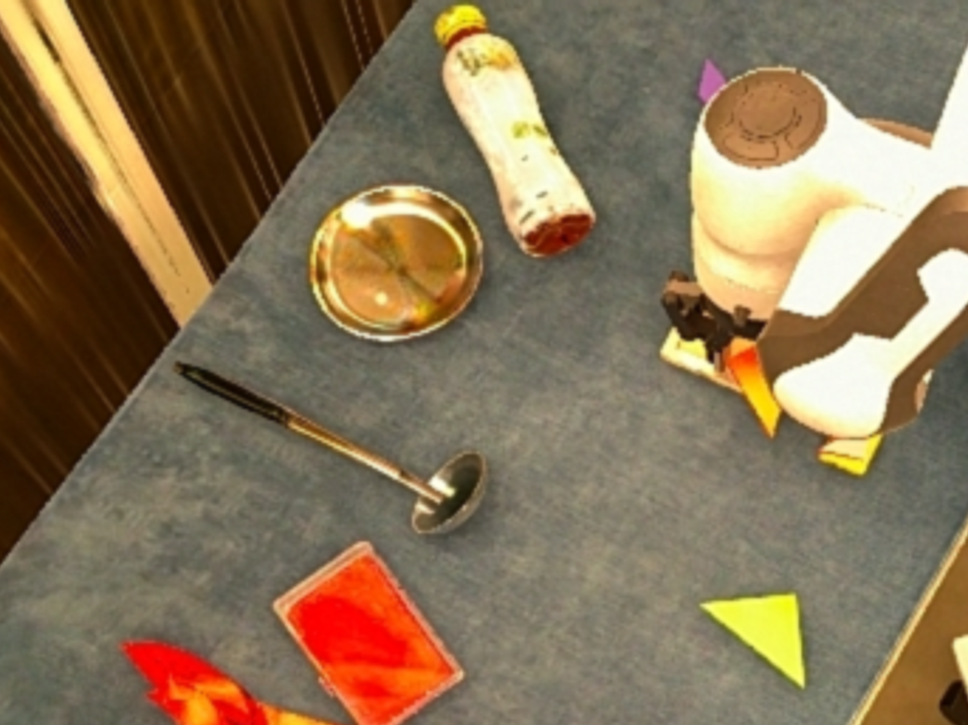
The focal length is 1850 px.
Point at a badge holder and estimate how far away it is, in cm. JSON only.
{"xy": [342, 630], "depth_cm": 132.1}
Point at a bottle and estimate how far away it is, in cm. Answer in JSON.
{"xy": [534, 218], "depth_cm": 139.1}
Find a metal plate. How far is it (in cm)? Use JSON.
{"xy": [407, 263], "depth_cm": 144.6}
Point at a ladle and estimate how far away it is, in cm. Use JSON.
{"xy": [444, 495], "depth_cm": 136.5}
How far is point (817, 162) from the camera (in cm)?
103.1
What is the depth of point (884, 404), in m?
1.023
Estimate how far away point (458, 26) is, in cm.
147.7
